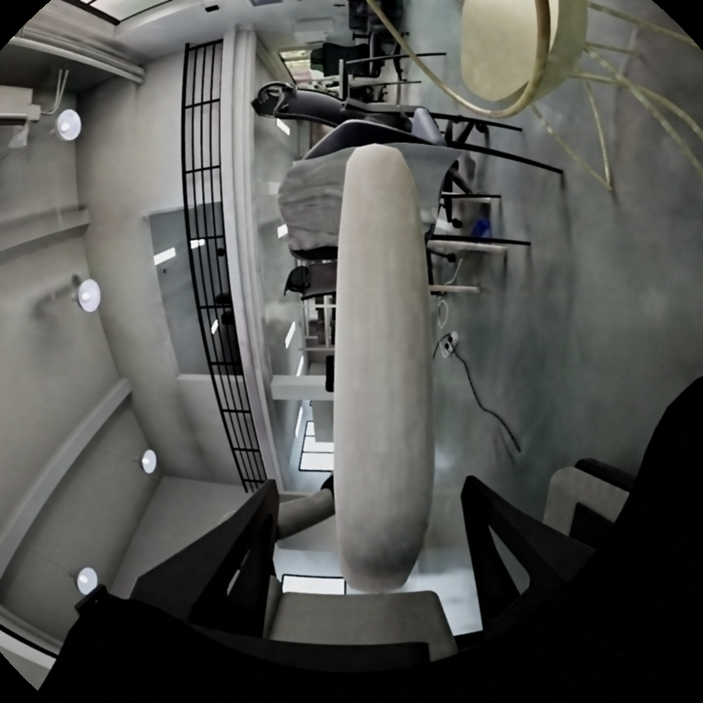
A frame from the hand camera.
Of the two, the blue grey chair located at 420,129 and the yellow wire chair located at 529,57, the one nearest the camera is the yellow wire chair.
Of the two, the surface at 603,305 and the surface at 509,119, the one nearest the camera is the surface at 603,305.
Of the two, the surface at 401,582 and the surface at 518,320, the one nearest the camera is the surface at 401,582.
